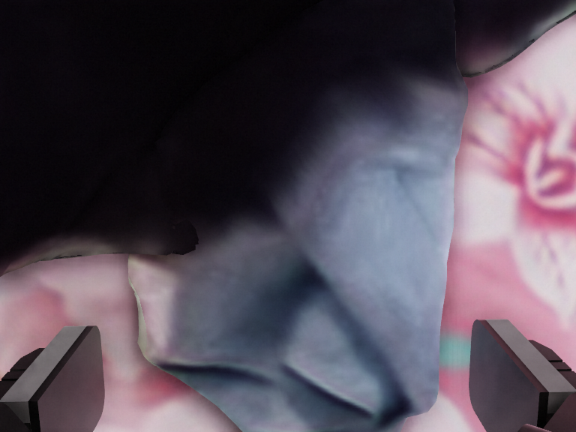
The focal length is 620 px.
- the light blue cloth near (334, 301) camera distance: 15.2 centimetres
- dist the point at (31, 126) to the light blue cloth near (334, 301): 7.9 centimetres
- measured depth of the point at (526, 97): 15.8 centimetres
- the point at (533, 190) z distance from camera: 16.1 centimetres
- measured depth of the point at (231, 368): 16.0 centimetres
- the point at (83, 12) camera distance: 12.7 centimetres
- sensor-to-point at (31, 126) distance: 13.4 centimetres
